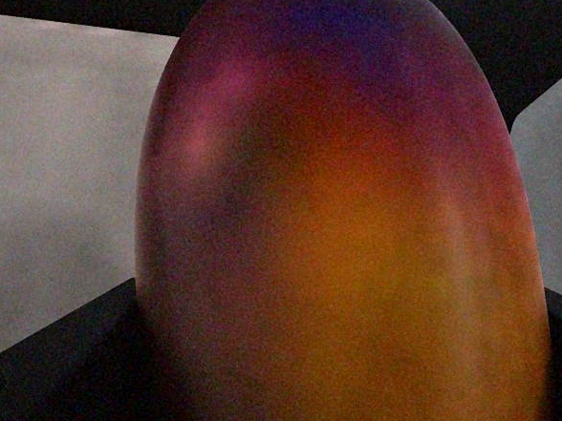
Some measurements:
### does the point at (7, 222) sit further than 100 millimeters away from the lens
Yes

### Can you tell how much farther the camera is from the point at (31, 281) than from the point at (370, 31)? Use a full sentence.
Along the depth axis, the point at (31, 281) lies beyond the point at (370, 31) by 98 millimeters.

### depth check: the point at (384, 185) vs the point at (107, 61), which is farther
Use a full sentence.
Of the point at (384, 185) and the point at (107, 61), the one with the larger depth is the point at (107, 61).

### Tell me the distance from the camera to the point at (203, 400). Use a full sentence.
As far as I can tell, the point at (203, 400) is 79 millimeters from the camera.

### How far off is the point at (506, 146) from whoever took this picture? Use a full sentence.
The depth of the point at (506, 146) is 97 millimeters.

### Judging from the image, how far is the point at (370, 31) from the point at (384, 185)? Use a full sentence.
The 3D distance between the point at (370, 31) and the point at (384, 185) comes to 25 millimeters.

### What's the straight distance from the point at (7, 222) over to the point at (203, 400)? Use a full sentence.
The Euclidean distance from the point at (7, 222) to the point at (203, 400) measures 140 millimeters.

